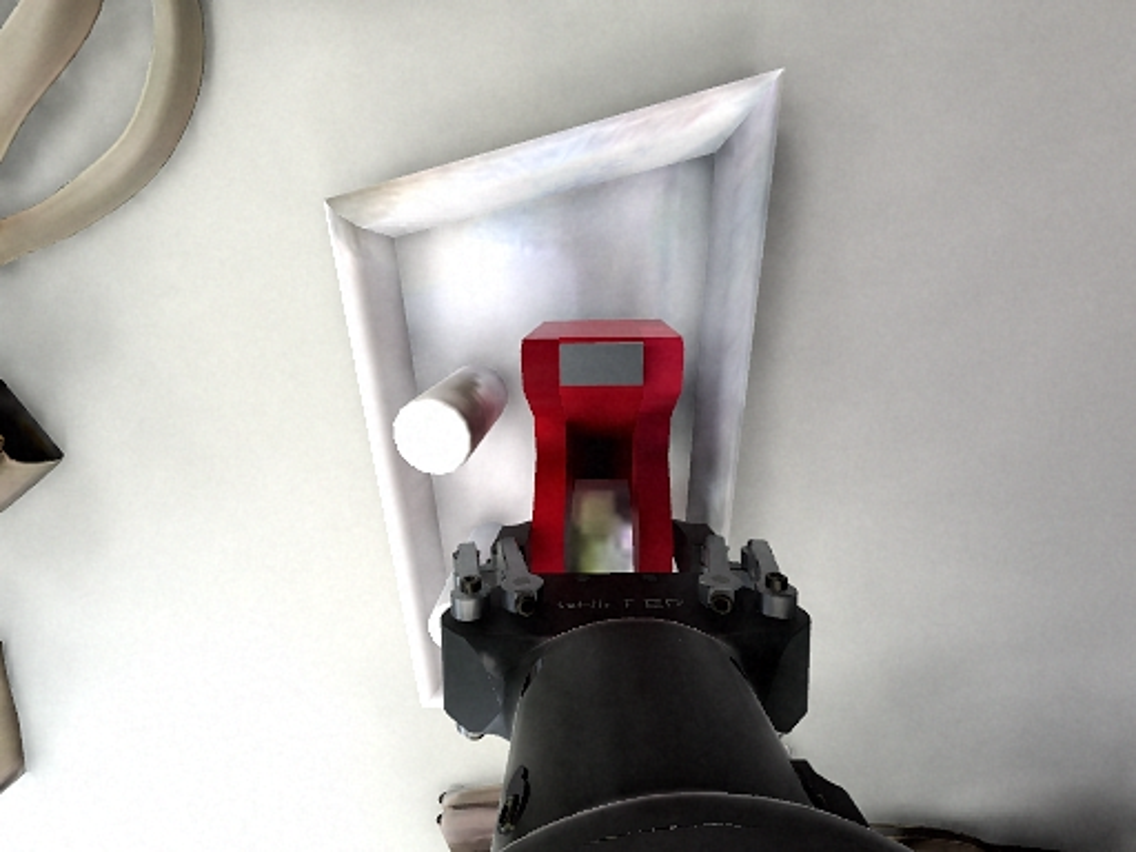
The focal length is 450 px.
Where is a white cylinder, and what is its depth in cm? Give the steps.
Location: (475, 393)
Edges: (432, 387), (474, 450)
Size in pixels = sqrt((474 - 432)**2 + (450 - 387)**2) = 76 px
Actual size ~ 3.4 cm
Distance = focal length * actual size / size in pixels = 450 * 3.4 / 76 = 20.1 cm
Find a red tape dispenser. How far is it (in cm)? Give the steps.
Location: (615, 491)
Edges: (535, 445), (669, 445)
Size in pixels = 669 - 535 = 134 px
Actual size ~ 6.0 cm
Distance = focal length * actual size / size in pixels = 450 * 6.0 / 134 = 20.1 cm
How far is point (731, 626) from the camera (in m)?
0.108
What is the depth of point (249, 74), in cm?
22.7
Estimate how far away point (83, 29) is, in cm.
19.9
